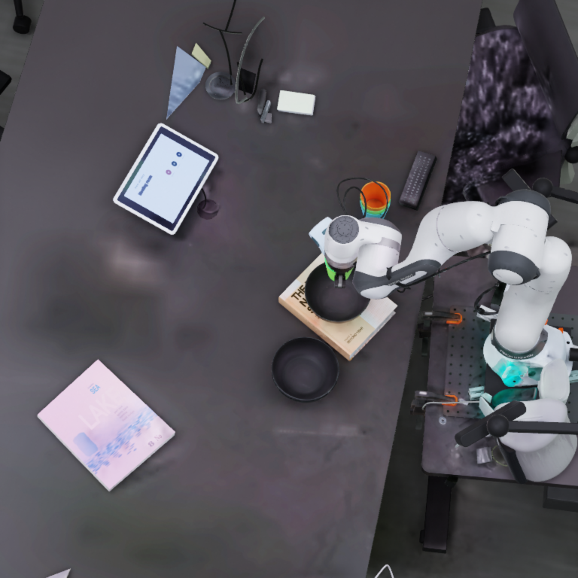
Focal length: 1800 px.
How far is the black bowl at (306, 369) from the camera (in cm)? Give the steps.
True size ≈ 17.1 cm
Edge pixels: (271, 369), (339, 369)
Size in pixels = 339 − 271 = 68 px
Distance = focal length × true size / size in pixels = 1800 × 17.1 / 68 = 452.6 cm
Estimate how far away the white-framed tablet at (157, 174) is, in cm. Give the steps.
True size ≈ 18.7 cm
Edge pixels: (135, 161), (196, 196)
Size in pixels = √((196 − 135)² + (196 − 161)²) = 70 px
Distance = focal length × true size / size in pixels = 1800 × 18.7 / 70 = 480.9 cm
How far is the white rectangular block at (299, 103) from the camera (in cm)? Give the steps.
True size ≈ 9.8 cm
Edge pixels: (278, 100), (313, 105)
Size in pixels = √((313 − 278)² + (105 − 100)²) = 35 px
Distance = focal length × true size / size in pixels = 1800 × 9.8 / 35 = 504.0 cm
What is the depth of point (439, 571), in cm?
516.1
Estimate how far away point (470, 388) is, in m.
4.540
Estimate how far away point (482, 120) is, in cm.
492.8
